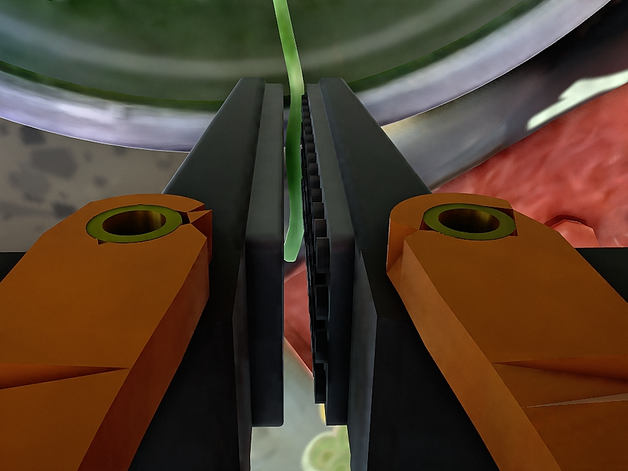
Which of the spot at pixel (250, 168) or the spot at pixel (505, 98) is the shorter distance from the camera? The spot at pixel (250, 168).
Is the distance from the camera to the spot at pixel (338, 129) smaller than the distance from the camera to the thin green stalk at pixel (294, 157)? Yep.
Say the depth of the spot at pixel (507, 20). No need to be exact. 5 in.
